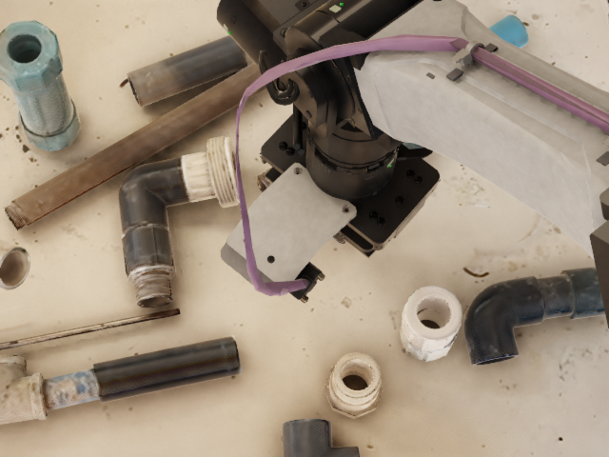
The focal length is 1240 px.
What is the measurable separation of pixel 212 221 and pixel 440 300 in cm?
18.1

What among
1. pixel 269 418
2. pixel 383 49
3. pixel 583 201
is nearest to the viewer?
pixel 583 201

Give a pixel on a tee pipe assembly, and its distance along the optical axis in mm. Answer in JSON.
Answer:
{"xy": [29, 392], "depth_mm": 820}

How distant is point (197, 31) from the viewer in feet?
3.150

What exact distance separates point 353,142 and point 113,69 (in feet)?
1.014

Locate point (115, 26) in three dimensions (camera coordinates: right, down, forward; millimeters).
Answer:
(-147, -157, 960)

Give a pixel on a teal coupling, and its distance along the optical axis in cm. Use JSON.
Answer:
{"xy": [37, 51], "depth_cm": 84.3}

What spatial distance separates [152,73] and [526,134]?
445 mm

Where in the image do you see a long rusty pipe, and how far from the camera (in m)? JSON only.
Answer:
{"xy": [156, 134], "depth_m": 0.903}

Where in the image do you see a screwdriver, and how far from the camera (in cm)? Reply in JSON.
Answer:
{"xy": [111, 325], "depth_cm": 86.1}

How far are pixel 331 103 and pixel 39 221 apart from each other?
0.339 meters

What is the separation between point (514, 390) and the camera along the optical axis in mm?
863

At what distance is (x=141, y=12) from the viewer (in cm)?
96.5

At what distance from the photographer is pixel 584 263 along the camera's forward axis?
35.40 inches

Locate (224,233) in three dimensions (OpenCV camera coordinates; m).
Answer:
(-0.059, 0.004, 0.899)

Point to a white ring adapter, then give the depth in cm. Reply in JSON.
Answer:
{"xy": [415, 330], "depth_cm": 82.1}

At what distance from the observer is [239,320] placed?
876 millimetres

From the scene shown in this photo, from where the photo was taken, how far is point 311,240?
77.5cm

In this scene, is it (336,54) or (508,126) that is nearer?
(508,126)

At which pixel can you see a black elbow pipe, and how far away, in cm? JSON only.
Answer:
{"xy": [209, 167], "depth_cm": 87.3}

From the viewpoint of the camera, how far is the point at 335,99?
63.6 cm

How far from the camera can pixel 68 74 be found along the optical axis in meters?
0.943

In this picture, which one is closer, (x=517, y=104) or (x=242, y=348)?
(x=517, y=104)
